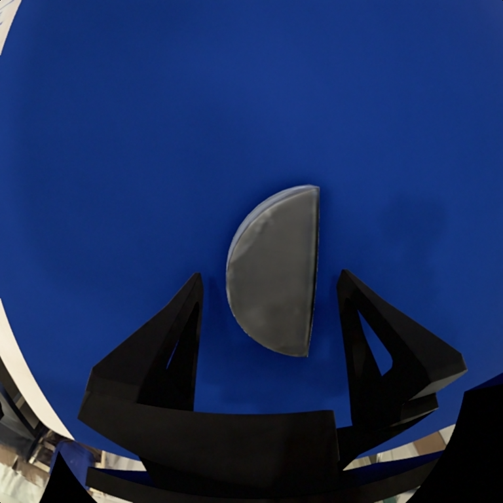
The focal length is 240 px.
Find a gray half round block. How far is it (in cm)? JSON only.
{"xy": [256, 272], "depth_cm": 12.6}
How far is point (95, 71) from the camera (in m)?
0.104
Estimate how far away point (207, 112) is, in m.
0.119
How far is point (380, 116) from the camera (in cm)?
12.2
